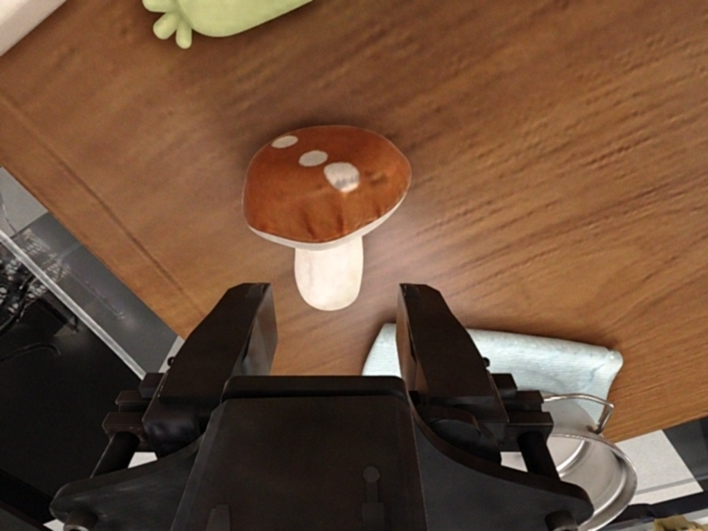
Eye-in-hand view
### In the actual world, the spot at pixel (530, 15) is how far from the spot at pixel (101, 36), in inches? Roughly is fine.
~5 in

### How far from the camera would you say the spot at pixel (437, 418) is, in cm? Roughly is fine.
~8 cm

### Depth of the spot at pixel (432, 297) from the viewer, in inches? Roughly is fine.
~5 in

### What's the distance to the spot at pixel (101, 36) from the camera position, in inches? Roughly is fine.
~5 in

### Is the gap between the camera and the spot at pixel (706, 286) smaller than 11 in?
yes

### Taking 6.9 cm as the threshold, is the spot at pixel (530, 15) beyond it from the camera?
yes

